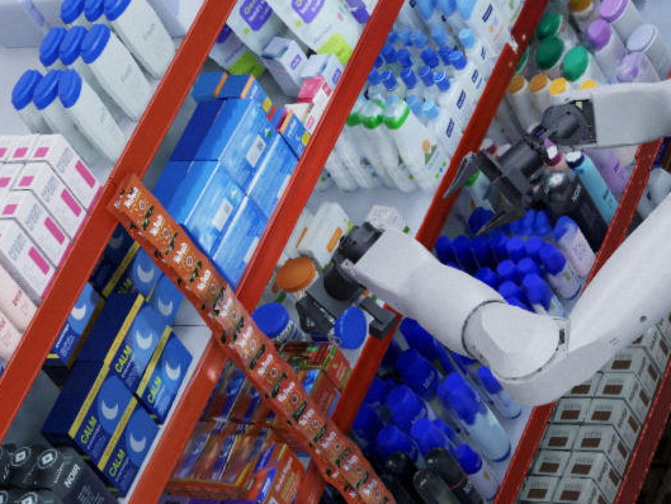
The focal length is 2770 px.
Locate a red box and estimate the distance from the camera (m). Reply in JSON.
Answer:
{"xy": [280, 480], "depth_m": 4.218}

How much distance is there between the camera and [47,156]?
150.04 inches

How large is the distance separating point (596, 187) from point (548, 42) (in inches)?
12.72

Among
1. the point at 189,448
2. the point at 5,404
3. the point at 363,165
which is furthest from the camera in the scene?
the point at 363,165

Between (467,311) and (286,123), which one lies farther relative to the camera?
(286,123)

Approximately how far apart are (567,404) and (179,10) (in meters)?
1.256

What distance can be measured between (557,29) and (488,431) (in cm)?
84.4

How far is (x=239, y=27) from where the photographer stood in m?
4.367

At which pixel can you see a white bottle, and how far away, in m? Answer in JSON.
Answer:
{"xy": [447, 99], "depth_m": 4.608}

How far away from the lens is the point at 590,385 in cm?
491.8

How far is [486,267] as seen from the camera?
186.38 inches

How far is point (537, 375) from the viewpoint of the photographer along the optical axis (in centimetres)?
379.0

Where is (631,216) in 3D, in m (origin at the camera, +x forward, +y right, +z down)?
(4.854, 0.518, -0.062)

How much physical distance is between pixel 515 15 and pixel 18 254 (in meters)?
1.321

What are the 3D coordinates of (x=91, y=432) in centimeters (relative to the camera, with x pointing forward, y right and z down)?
(390.1, -34.3, 25.4)

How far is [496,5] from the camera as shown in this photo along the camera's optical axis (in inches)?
186.50

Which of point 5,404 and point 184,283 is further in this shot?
point 184,283

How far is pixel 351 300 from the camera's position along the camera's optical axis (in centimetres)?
427.6

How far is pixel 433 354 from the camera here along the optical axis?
4630 millimetres
